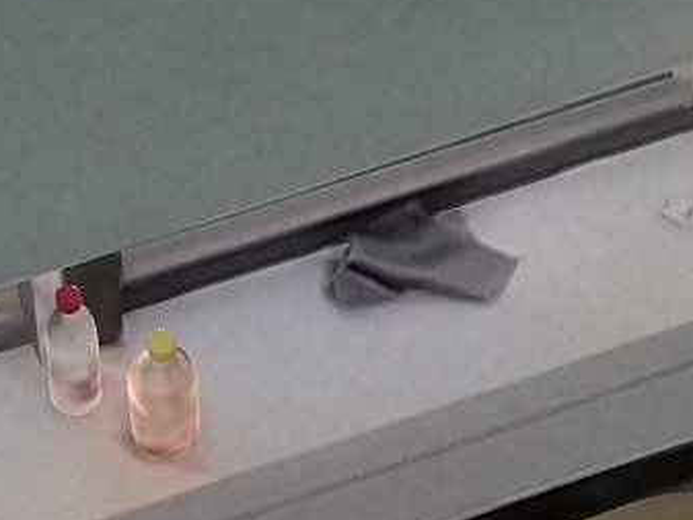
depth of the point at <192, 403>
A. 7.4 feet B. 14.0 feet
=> B
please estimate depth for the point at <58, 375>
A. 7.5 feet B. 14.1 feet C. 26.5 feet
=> B
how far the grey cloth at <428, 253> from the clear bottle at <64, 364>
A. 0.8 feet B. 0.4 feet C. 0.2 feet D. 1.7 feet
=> D
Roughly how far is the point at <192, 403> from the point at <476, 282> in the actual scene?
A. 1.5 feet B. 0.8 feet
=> A
